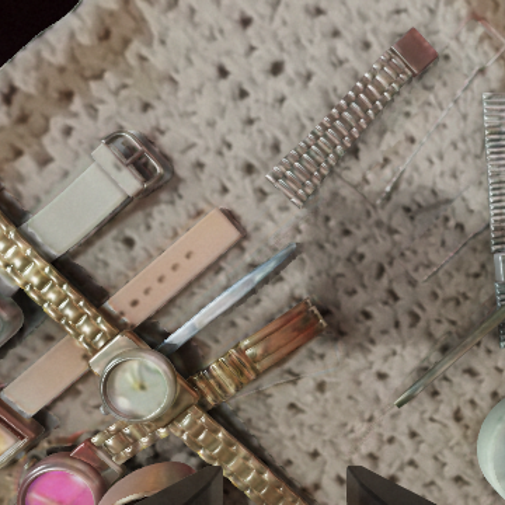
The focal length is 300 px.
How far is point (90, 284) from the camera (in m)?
0.133
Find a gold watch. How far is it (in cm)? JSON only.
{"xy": [150, 386], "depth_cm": 12.4}
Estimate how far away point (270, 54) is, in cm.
12.9
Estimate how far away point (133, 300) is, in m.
0.131
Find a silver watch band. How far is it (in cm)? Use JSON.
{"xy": [500, 110], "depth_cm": 13.0}
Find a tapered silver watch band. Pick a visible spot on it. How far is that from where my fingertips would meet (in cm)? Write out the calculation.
Where the fingertips would meet: pixel (284, 478), depth ≈ 8.1 cm
Tapered silver watch band: pixel (319, 156), depth ≈ 12.9 cm
Ahead = object depth − fingertip depth = 12.9 − 8.1 = 4.8 cm
Right of the fingertips ≈ 1.5 cm
Down from the fingertips ≈ -10.2 cm
Distance = √(ahead² + right² + down²) = √(4.8² + 1.5² + (-10.2)²) = 11.4 cm
